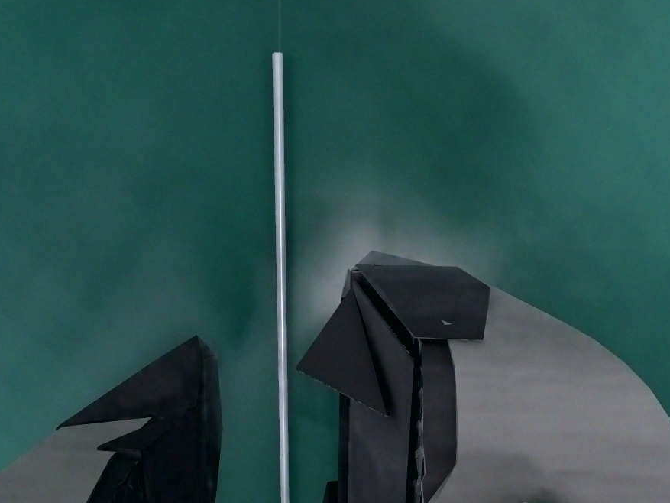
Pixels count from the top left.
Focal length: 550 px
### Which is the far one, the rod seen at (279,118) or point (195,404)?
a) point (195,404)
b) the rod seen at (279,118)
b

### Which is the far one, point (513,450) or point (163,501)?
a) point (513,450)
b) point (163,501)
b

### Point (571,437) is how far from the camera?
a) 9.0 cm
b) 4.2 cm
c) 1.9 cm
b

